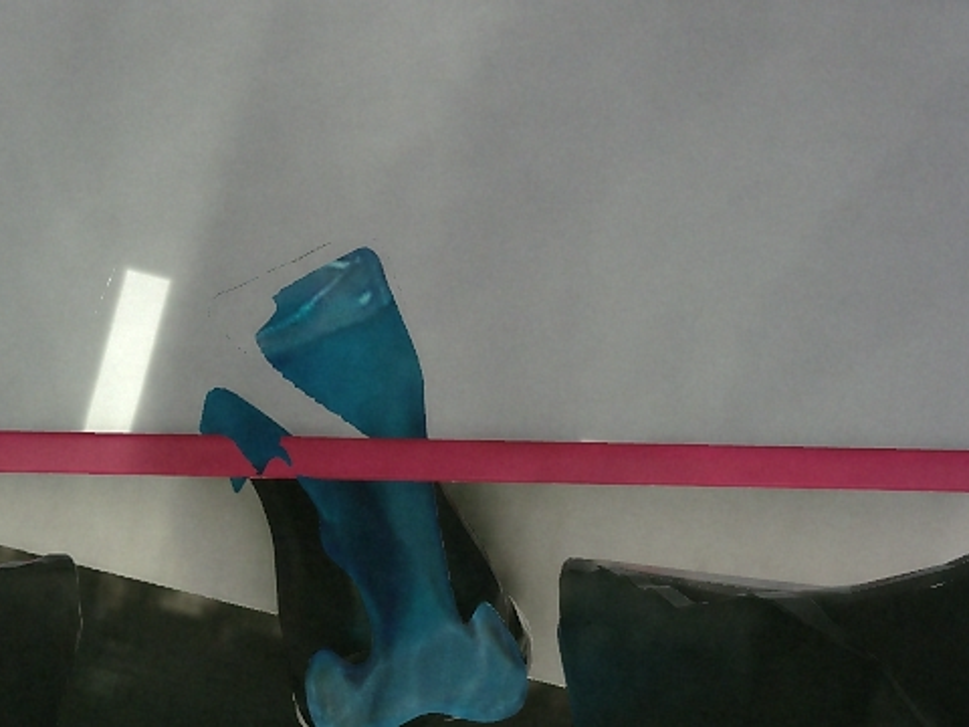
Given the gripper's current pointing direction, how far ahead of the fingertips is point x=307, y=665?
5 mm
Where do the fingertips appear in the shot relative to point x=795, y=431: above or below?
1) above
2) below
2
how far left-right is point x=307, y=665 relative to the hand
Left by 2 mm
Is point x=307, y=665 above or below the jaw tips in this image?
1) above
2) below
2
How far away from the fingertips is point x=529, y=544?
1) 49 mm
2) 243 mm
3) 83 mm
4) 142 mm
1
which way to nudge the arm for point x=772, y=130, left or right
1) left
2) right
2
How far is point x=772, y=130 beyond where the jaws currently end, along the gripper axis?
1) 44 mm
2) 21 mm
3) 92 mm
1
